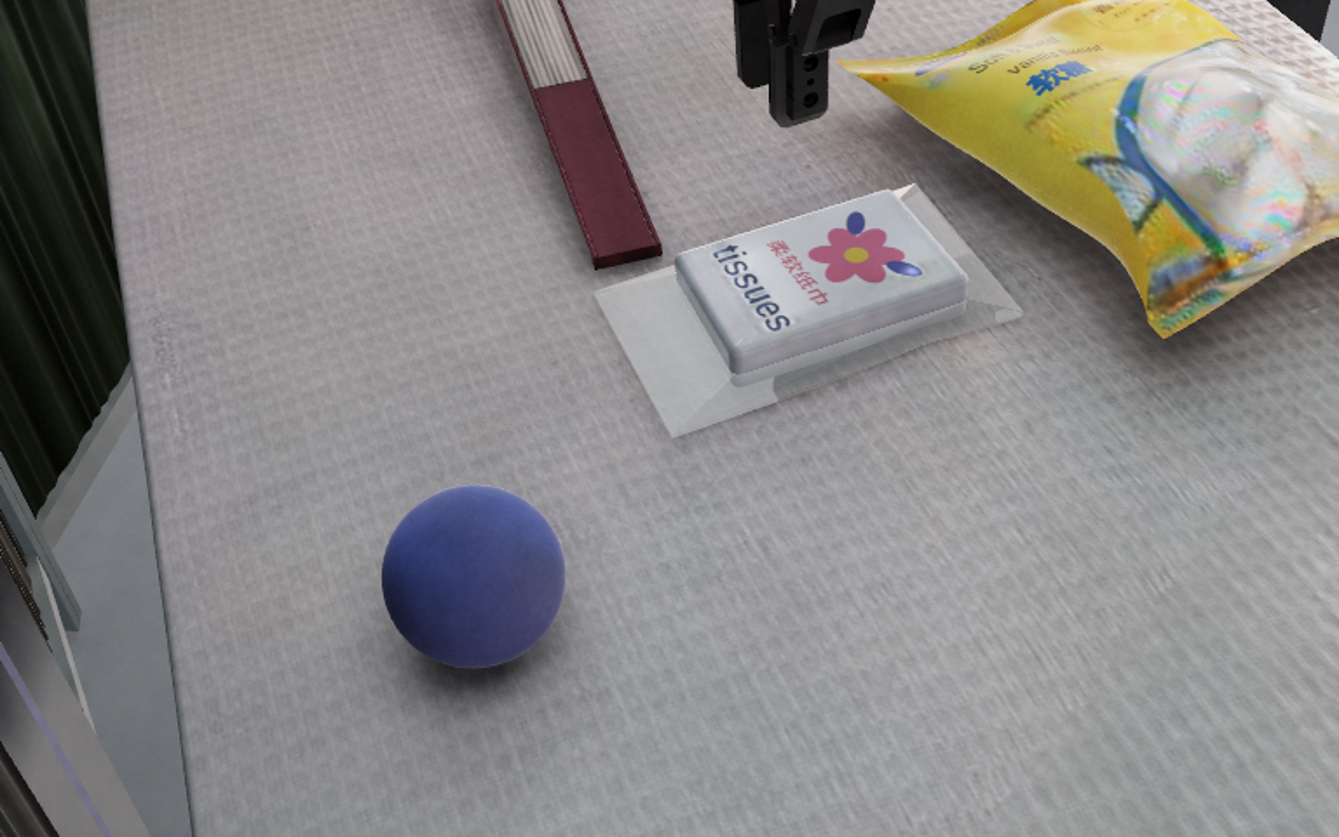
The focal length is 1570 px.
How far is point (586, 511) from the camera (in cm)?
58.7
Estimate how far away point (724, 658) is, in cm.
53.4
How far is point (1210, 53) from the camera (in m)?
0.70
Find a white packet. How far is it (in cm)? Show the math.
Location: (713, 318)
Endpoints: (629, 362), (966, 244)
Span in pixels = √((966 − 629)² + (362 − 244)²) = 357 px
Physical span ≈ 15.7 cm
Distance from the camera = focal length × physical span ÷ span in pixels = 1570 × 15.7 ÷ 357 = 69.0 cm
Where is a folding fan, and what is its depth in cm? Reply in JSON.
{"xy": [602, 229], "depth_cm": 69.7}
